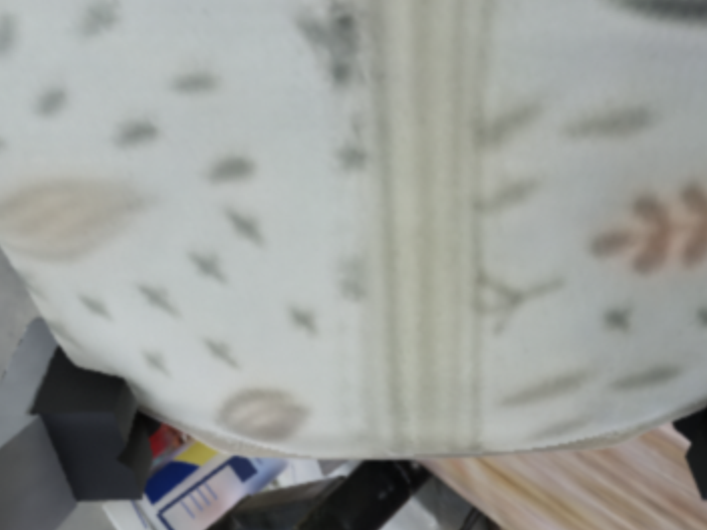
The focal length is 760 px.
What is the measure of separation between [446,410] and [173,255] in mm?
32

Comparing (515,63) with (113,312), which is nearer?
(515,63)

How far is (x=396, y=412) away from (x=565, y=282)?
2.3 centimetres

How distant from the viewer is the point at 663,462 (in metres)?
0.310

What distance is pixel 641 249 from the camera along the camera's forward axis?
0.231 ft

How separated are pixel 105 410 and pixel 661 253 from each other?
0.061 meters

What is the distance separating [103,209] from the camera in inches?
2.79

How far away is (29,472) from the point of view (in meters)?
0.087

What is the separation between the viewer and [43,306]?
83mm

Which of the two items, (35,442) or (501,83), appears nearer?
(501,83)

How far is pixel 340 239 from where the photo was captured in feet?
0.225

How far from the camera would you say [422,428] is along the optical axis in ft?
0.271

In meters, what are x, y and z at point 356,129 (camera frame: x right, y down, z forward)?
(0.000, -0.011, 0.062)

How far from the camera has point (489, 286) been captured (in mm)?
71

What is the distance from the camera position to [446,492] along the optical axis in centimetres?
60.3

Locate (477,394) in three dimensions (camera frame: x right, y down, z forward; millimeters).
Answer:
(13, 13, 78)

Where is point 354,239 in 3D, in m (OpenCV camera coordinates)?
(0.000, -0.002, 0.069)

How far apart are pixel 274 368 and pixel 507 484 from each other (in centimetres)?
38.4

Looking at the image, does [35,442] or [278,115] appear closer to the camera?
[278,115]

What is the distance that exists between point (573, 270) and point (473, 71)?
0.022 meters

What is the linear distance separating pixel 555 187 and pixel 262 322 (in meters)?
0.031
